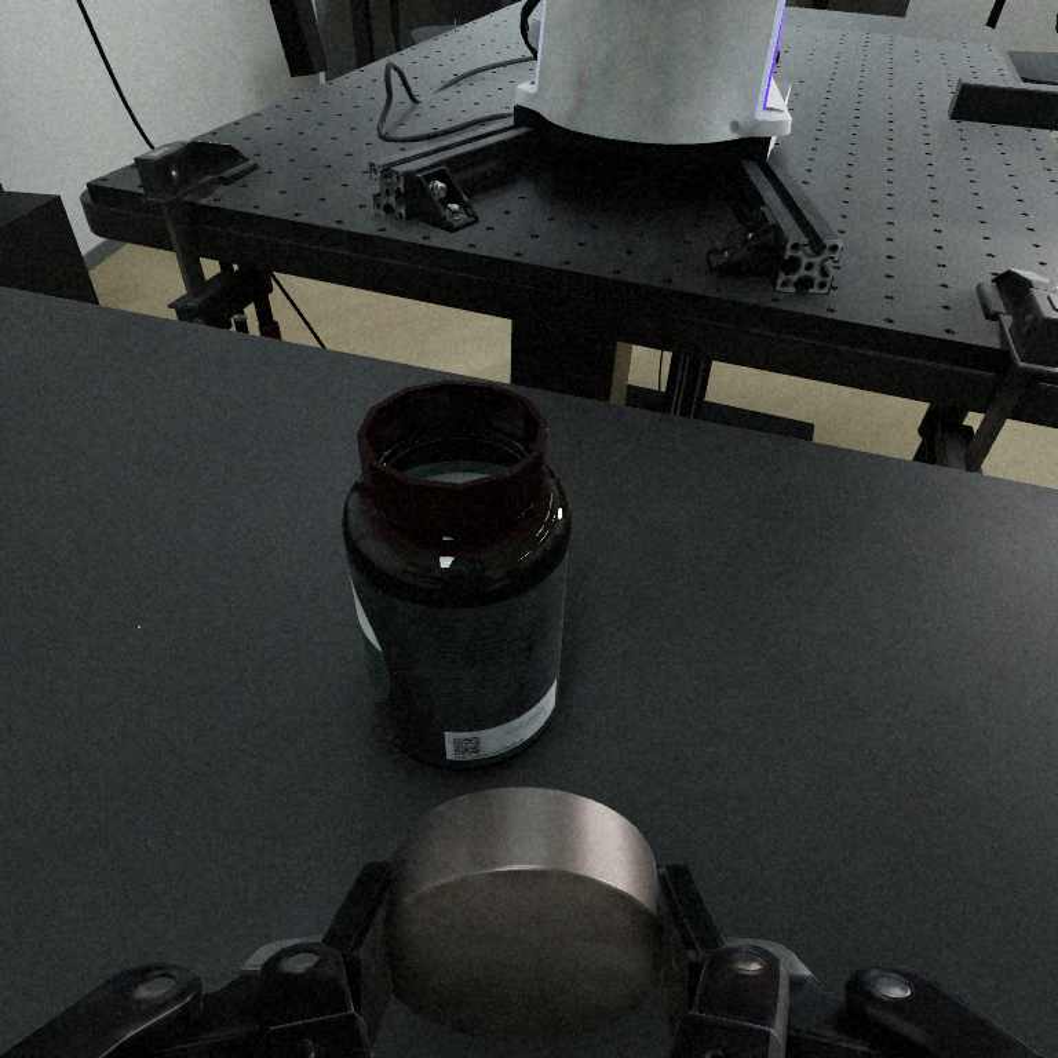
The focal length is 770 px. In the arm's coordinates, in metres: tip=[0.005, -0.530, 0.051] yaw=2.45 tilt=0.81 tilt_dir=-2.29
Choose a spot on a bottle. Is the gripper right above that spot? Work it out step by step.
Bottle: pixel (460, 546)
Going straight down, the gripper lands at: (519, 1005)
Error right in the image ≈ -0.016 m
Error up in the image ≈ 0.073 m
Image right, in the arm's axes = (cos(yaw), sin(yaw)) = (cos(2.45), sin(2.45)) = (-0.770, 0.638)
Image up, in the arm's axes = (-sin(yaw), cos(yaw)) = (-0.638, -0.770)
Move = error right × image right + error up × image up = -0.016 × (-0.770, 0.638) + 0.073 × (-0.638, -0.770) = (-0.034, -0.066) m
Goal = tip + move = (0.005, -0.530) + (-0.034, -0.066) = (-0.029, -0.596) m
Length of the move = √((-0.034)² + (-0.066)²) = 0.074 m
Lined up (within 0.02 m)? 0.074 ≥ 0.02, so no
